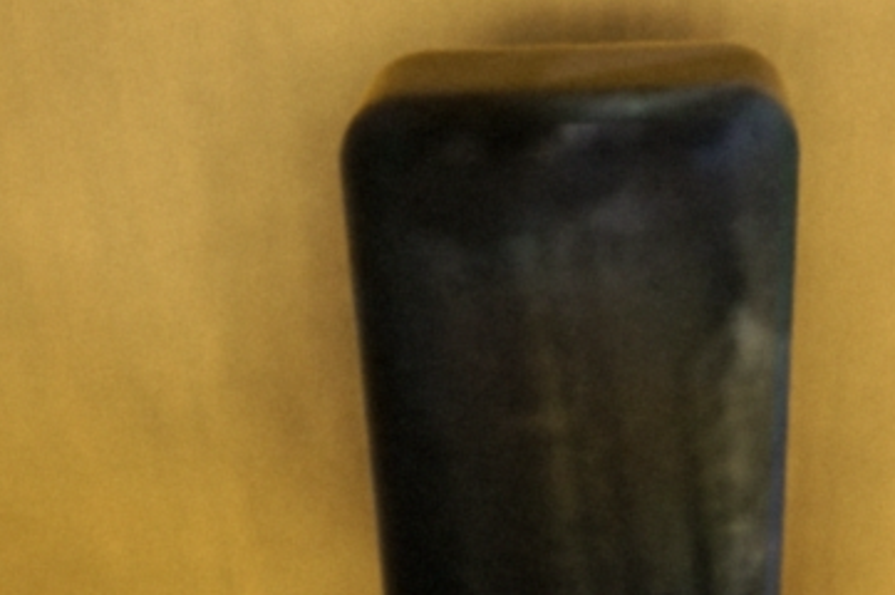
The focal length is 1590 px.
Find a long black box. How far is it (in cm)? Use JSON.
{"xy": [531, 211], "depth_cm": 14.7}
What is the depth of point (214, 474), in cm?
20.6
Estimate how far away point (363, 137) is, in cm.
14.7
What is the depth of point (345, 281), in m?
0.193
